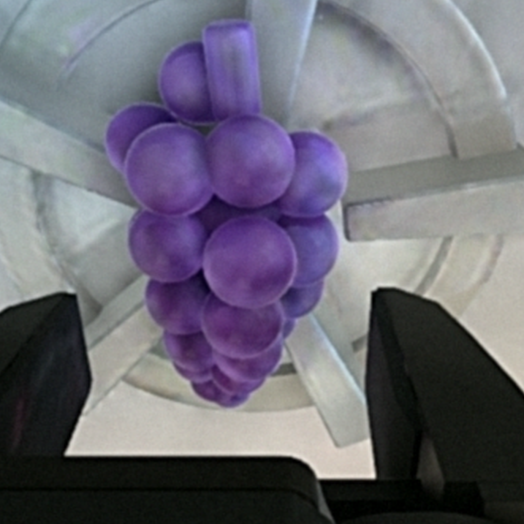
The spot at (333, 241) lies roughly three centimetres from the fingertips.
